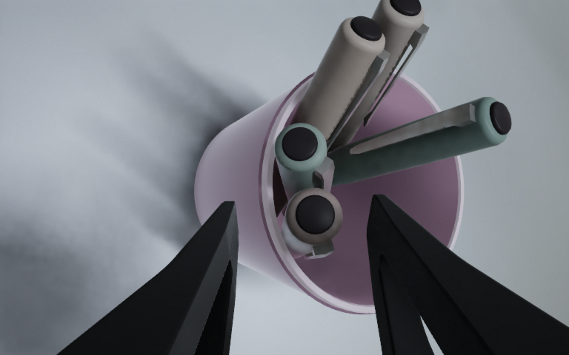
Is the surface at (405, 187) on the gripper's line, within 4cm? Return a boolean.
=> False
Is the surface at (17, 81) on the gripper's line, within 5cm? Return a boolean.
=> False
How far is the surface at (17, 81) beyond where the jaws currently end, along the gripper axis?
=> 8.8cm forward.
